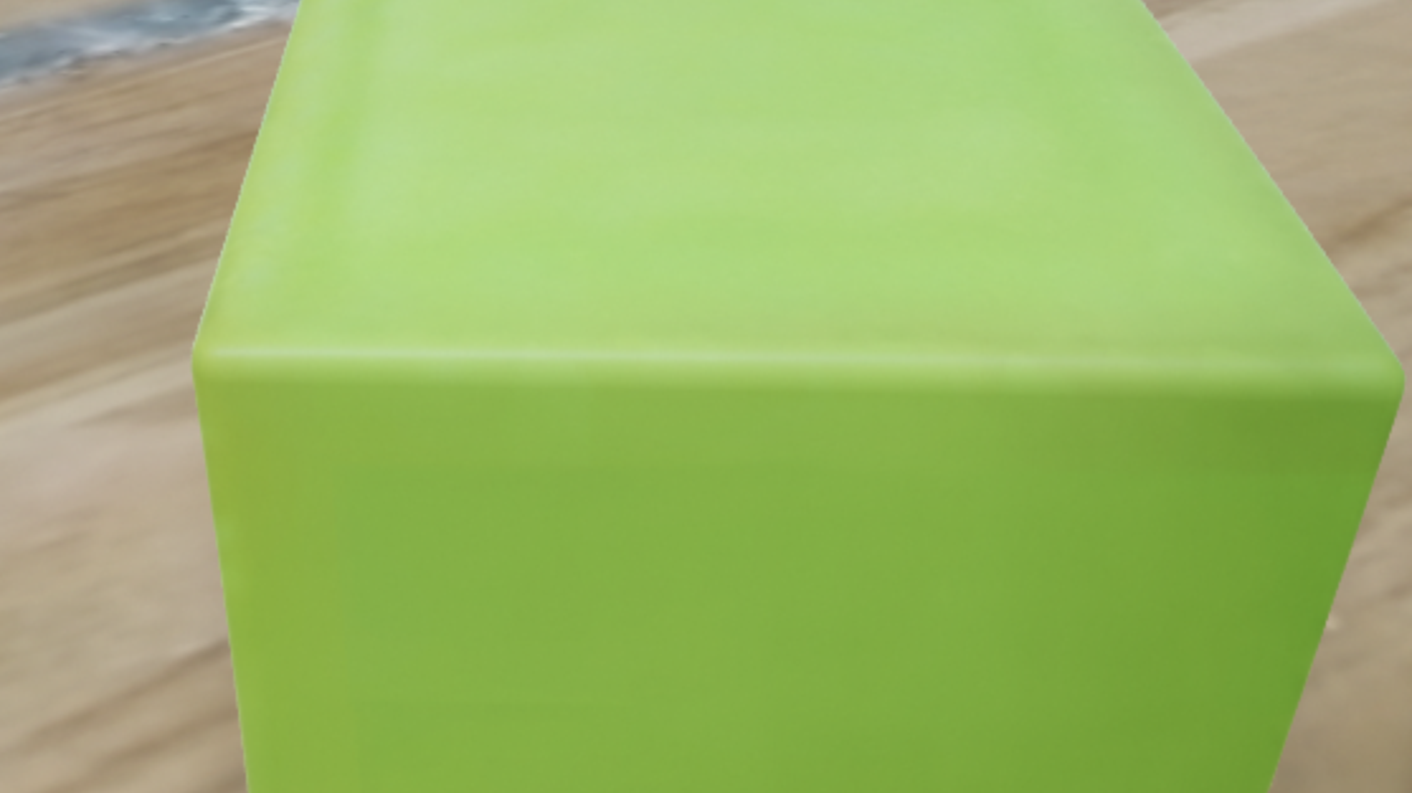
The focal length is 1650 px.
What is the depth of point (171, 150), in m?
0.199
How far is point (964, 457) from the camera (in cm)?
7.5
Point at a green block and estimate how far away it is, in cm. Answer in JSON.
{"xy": [809, 290], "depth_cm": 7.7}
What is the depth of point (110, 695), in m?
0.126
